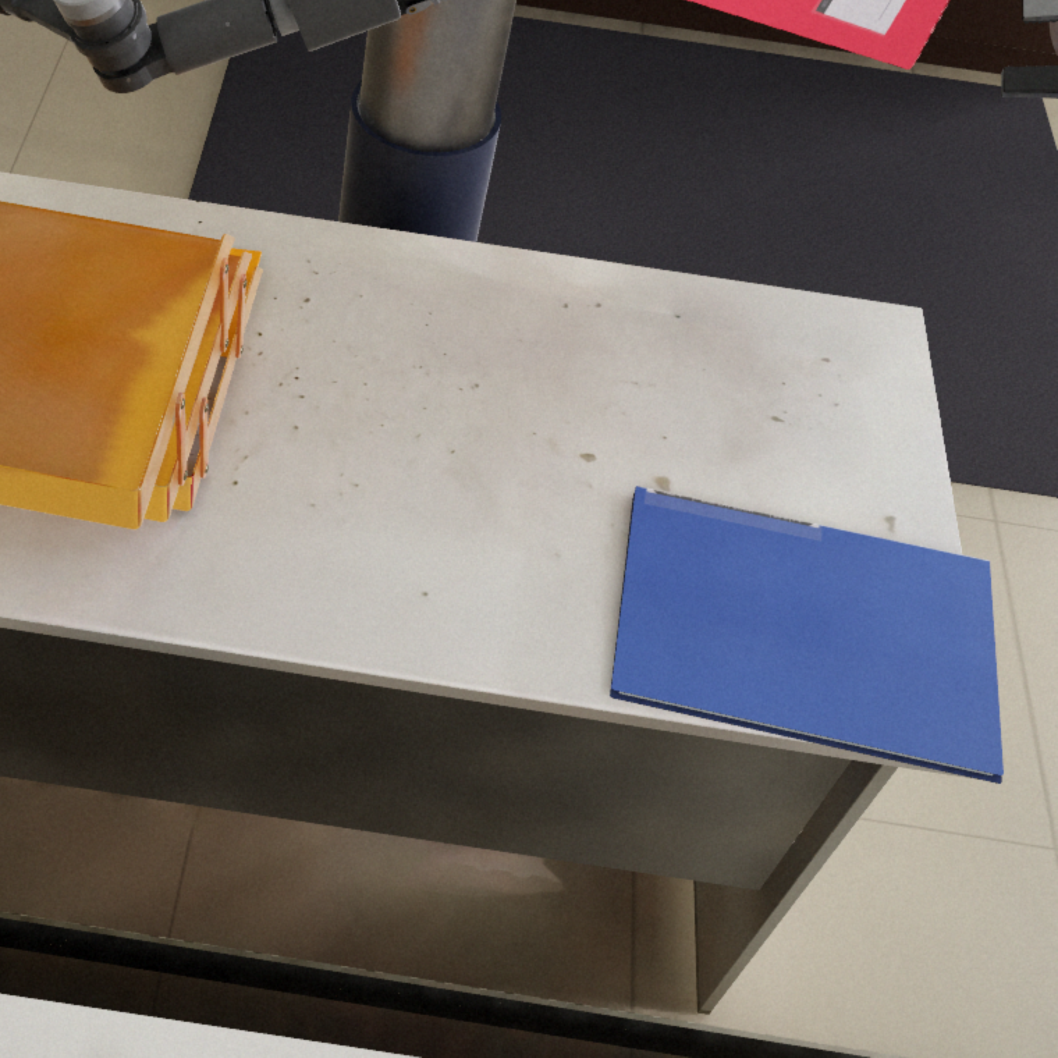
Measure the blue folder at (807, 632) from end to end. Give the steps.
Physical span: about 35.1 cm
Endpoints: (622, 593), (996, 672)
Apparent span = sqrt((996 - 622)^2 + (672 - 593)^2) = 382 px
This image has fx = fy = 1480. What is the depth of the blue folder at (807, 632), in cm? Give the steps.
Depth = focal length * physical span / apparent span = 1480 * 35.1 / 382 = 136.0 cm
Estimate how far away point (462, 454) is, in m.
1.497
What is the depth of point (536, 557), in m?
1.423
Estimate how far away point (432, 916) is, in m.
1.959
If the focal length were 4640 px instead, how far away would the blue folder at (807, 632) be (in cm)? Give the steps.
Depth = focal length * physical span / apparent span = 4640 * 35.1 / 382 = 426.3 cm
